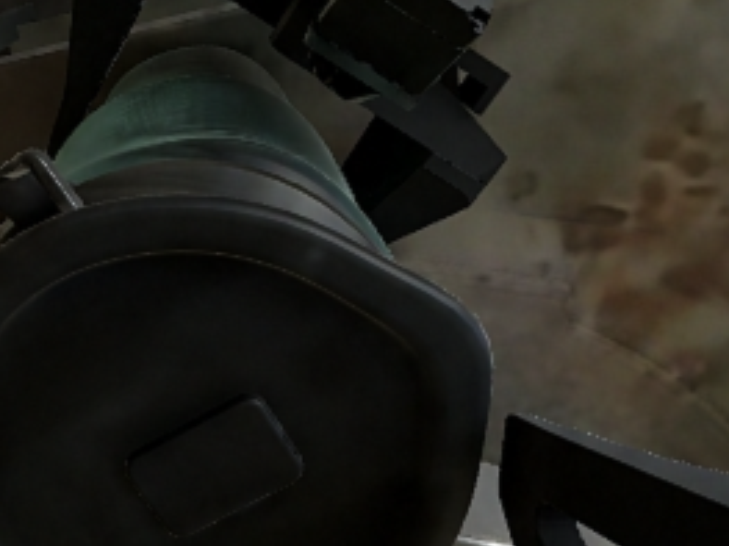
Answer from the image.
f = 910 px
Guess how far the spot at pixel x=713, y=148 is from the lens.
0.368 m
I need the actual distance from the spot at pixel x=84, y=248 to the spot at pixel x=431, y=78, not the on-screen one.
0.081 m
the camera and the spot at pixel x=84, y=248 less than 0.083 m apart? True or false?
false
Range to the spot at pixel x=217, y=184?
0.136 m
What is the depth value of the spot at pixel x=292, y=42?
0.232 m
